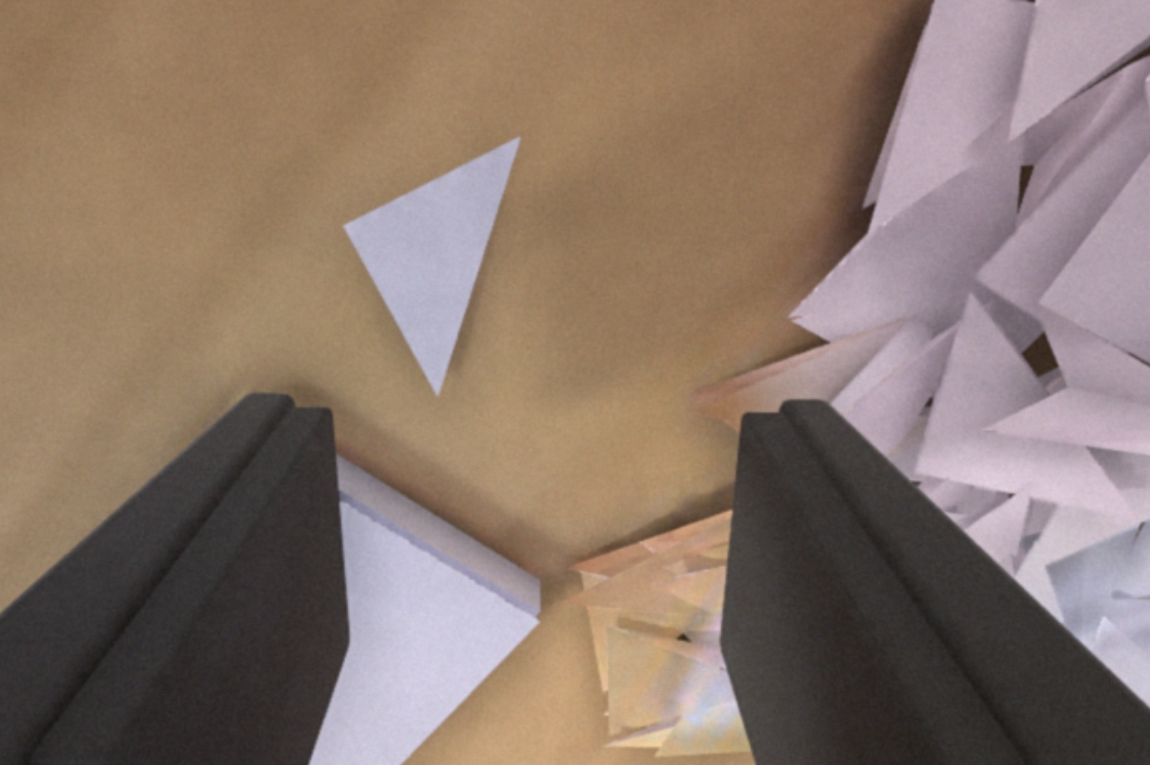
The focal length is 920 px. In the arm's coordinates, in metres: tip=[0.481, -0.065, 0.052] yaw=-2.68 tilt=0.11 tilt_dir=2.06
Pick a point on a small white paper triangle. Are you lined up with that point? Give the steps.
Small white paper triangle: pixel (461, 204)
Going straight down, the gripper lands at: (537, 382)
Offset right in the picture ~ -0.008 m
Offset up in the picture ~ 0.021 m
Picture right, in the arm's axes = (cos(yaw), sin(yaw)) = (cos(-2.68), sin(-2.68)) = (-0.895, -0.445)
Picture up, in the arm's axes = (-sin(yaw), cos(yaw)) = (0.445, -0.895)
Move = offset right * picture right + offset up * picture up = -0.008 * (-0.895, -0.445) + 0.021 * (0.445, -0.895) = (0.017, -0.015) m
Target = tip + move = (0.481, -0.065) + (0.017, -0.015) = (0.498, -0.080) m
Distance to move = sqrt(0.017**2 + (-0.015)**2) = 0.023 m
Lined up (within 0.02 m)? 0.023 >= 0.02, so no
